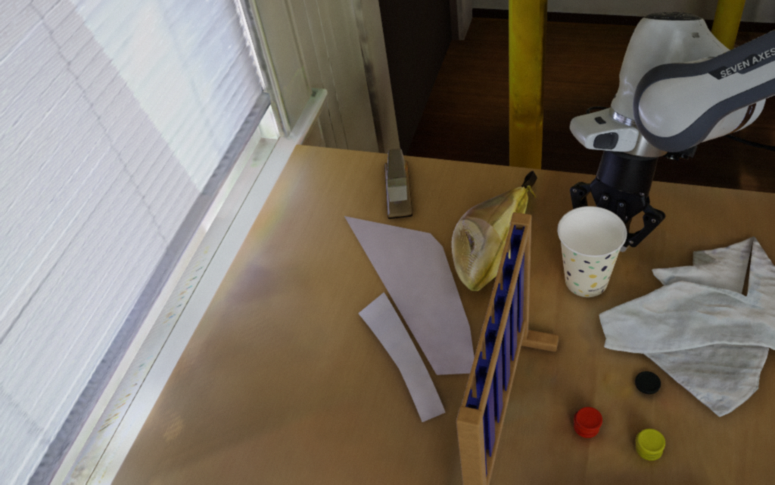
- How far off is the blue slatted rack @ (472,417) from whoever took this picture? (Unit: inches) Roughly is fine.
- 28 inches
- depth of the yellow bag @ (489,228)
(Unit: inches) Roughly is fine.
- 45 inches
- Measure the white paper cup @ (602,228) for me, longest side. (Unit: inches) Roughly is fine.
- 5 inches
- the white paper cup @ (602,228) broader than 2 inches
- yes
